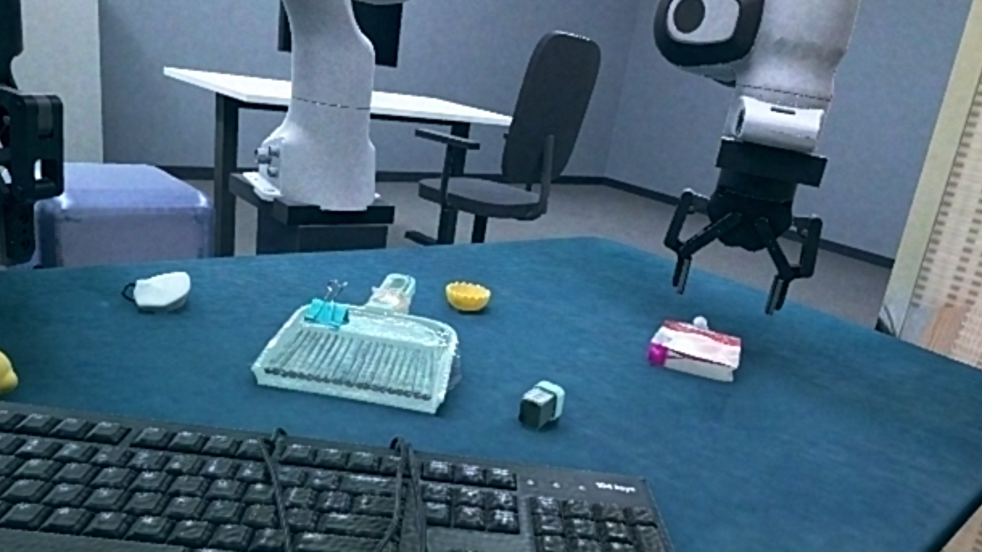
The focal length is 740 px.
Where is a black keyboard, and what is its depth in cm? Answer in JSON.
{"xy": [147, 515], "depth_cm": 36.5}
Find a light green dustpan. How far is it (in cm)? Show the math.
Pixel: (364, 366)
Opposite edges: (286, 321), (460, 351)
Size in pixels = √((460 − 286)² + (351 − 321)²) = 177 px
Actual size ≈ 14.3 cm
Distance = focal length × actual size / size in pixels = 740 × 14.3 / 177 = 59.8 cm
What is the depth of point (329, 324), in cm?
60.8
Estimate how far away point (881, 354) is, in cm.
89.8
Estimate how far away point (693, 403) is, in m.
0.66
